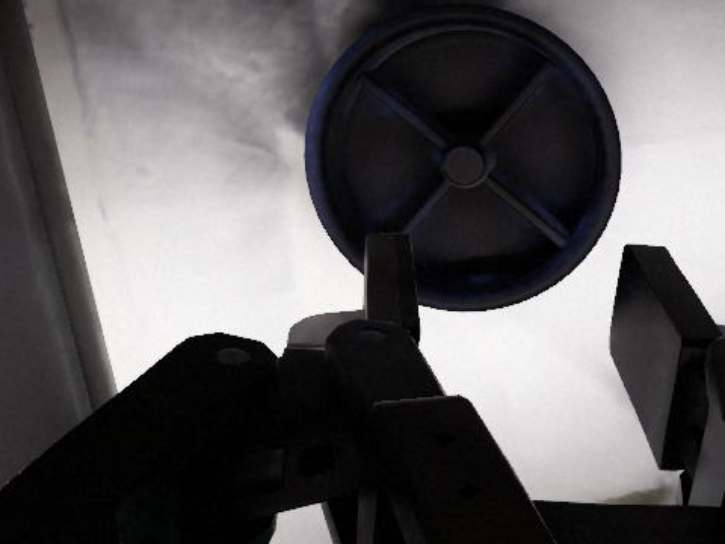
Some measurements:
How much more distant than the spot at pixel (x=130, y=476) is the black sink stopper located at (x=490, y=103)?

6.4 inches

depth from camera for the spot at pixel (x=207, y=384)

4.6 inches

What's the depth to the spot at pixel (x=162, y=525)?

4.2 inches

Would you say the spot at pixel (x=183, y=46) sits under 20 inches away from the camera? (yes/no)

yes

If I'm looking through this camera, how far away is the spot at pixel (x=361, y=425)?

4.3 inches

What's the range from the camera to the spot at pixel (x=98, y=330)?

11.4 inches

